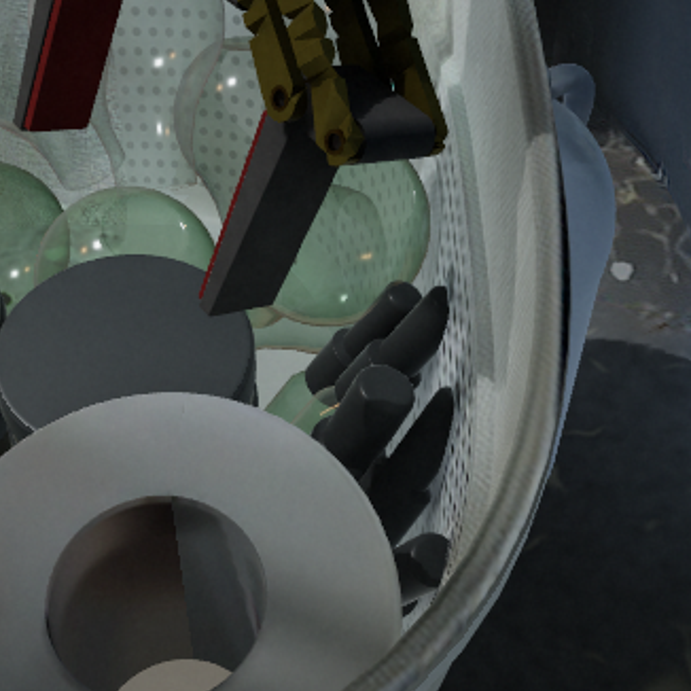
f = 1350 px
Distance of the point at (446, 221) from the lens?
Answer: Approximately 42.8 centimeters
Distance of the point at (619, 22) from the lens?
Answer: Approximately 98.6 centimeters
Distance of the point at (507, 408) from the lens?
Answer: Approximately 32.3 centimeters
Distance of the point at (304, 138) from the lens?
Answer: Approximately 32.0 centimeters
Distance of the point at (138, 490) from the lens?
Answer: Approximately 31.6 centimeters
